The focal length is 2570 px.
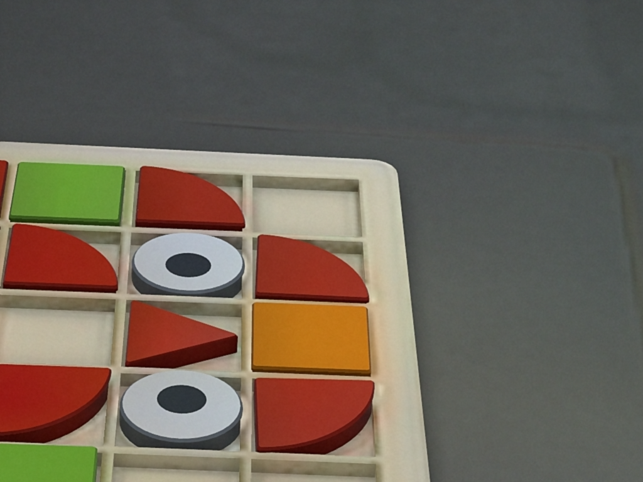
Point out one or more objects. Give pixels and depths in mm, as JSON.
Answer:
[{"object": "red quarter tile", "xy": [339, 407], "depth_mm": 545}, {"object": "green square tile", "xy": [97, 197], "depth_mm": 613}, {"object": "orange square tile", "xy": [328, 351], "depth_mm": 563}, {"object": "red triangle tile", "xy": [147, 334], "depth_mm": 564}, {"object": "white eye tile", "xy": [198, 263], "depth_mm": 590}]

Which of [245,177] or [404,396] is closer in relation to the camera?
[404,396]

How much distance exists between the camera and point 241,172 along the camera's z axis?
0.629 m

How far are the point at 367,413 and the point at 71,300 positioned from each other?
0.251 ft

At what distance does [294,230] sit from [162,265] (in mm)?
40

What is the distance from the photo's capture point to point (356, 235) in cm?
61.4

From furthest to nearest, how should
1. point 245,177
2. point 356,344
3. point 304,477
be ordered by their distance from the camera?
point 245,177 > point 356,344 > point 304,477

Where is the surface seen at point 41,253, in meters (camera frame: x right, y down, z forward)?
(-0.064, 0.003, 0.590)

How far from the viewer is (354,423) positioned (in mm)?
541

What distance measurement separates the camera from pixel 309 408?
544 mm

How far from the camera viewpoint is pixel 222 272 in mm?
588

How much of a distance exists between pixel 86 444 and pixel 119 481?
0.015m

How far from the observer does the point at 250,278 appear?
23.16 inches

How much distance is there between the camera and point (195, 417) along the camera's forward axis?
53.9cm

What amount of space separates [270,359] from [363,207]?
72 mm

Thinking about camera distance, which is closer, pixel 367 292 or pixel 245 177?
pixel 367 292

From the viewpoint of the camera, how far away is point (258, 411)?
54.2 cm

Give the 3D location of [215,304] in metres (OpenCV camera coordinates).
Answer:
(-0.024, 0.014, 0.579)
